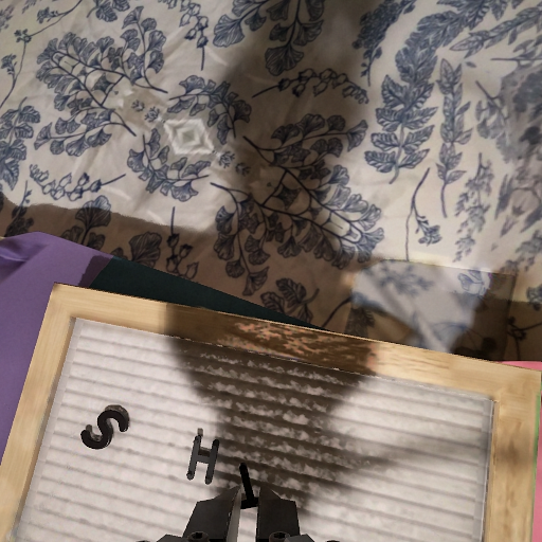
Range to pixel (281, 437)? Roughly is fine. Reply in plain English. -> The depth is 7 inches.
Along the viewing direction, how far away is pixel (158, 455)? Roughly is fine. Reply in plain English. -> 8 inches from the camera.
From this vantage point, how far off is pixel (179, 365)? Roughly is fine. Reply in plain English. -> I'd say 8 inches.
depth of pixel (3, 257)
Roughly is fine. Reply in plain English. -> Approximately 11 inches.
Depth ordering question: pixel (181, 540) in front of pixel (417, 488) relative to the camera? Yes or no? -> Yes.
So how far away from us is pixel (137, 508) in this picture? Roughly is fine. Reply in plain English. -> 8 inches from the camera.
How far apart, point to point, are pixel (3, 257) and pixel (281, 437)? Roughly is fine. Reply in plain English. -> Best guess: 8 inches.
